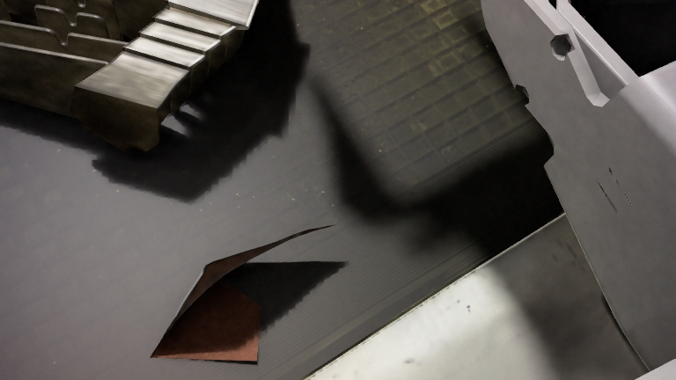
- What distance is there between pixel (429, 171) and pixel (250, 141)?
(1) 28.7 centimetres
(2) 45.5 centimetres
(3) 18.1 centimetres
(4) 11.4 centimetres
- 4
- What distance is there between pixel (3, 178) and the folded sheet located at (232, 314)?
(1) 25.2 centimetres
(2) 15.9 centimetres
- 2
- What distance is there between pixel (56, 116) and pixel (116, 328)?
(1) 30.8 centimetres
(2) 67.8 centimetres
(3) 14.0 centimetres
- 3
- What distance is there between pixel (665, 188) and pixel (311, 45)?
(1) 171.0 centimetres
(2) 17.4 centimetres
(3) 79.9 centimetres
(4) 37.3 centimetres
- 4
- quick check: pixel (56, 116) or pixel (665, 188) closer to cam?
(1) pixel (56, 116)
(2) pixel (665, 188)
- 2
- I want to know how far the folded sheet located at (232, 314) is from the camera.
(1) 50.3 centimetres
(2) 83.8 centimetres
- 1
